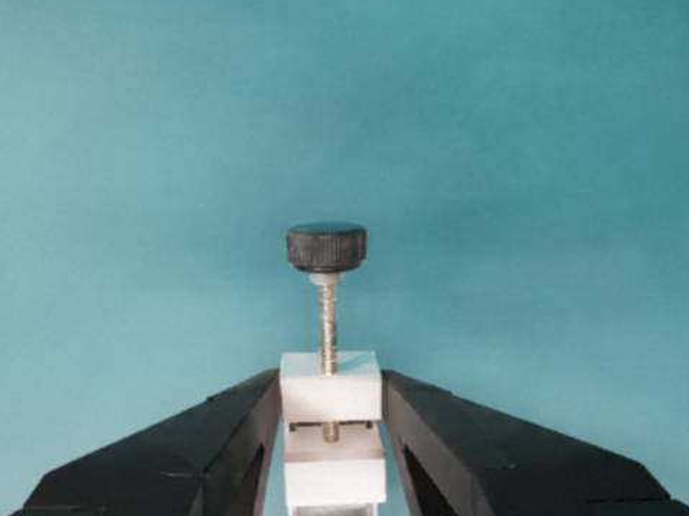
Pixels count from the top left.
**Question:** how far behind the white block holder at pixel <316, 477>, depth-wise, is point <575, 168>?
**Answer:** About 55 mm.

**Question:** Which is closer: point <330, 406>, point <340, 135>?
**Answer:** Point <330, 406>.

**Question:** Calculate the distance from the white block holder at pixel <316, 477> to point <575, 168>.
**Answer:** About 127 mm.

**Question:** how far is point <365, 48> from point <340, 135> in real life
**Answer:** About 30 mm.

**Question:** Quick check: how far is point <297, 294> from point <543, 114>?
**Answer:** About 98 mm.

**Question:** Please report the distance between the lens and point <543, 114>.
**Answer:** About 206 mm.

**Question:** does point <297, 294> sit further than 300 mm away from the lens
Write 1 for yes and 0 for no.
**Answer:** 0

